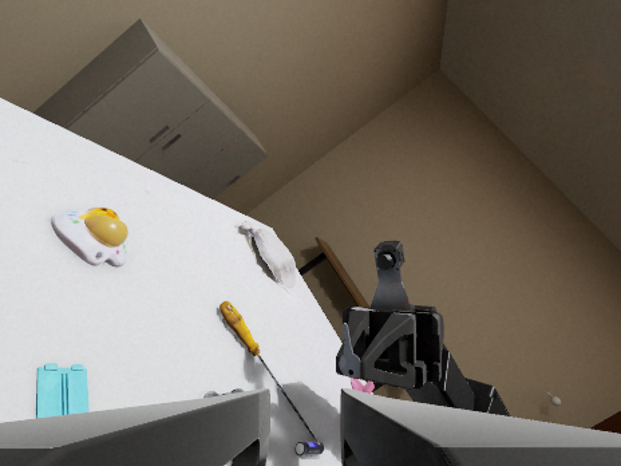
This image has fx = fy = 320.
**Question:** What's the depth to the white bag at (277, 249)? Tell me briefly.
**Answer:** I'd estimate 0.674 metres.

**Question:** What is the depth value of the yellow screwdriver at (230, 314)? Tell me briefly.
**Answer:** Approximately 0.416 metres.

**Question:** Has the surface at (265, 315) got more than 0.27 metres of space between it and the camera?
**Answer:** yes

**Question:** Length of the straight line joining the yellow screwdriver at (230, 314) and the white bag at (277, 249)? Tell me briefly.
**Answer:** About 0.270 metres.

